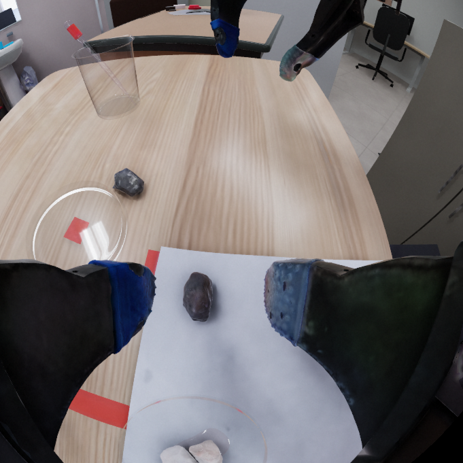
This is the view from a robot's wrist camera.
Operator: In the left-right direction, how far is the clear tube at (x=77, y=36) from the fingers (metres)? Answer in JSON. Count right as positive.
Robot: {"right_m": -0.154}
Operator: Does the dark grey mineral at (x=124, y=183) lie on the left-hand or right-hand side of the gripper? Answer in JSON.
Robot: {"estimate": "left"}
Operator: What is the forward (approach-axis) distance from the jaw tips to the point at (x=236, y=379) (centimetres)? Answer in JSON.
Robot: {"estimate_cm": 1.5}
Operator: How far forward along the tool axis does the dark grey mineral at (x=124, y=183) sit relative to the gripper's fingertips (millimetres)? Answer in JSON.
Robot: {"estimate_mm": 97}
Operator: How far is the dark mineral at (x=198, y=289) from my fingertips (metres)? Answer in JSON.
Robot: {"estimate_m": 0.038}
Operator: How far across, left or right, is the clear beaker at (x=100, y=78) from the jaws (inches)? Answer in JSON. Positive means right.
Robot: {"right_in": -4.6}
